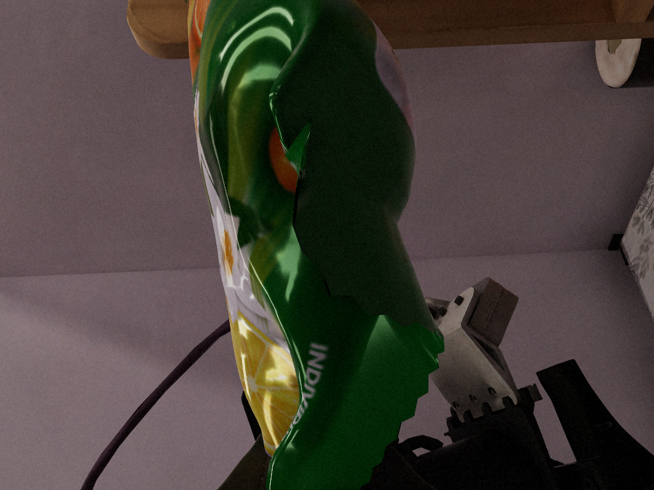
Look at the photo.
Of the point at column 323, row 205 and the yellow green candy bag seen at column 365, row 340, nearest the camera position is the point at column 323, row 205.
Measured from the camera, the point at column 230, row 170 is 8 centimetres away.
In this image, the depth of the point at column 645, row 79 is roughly 61 centimetres.
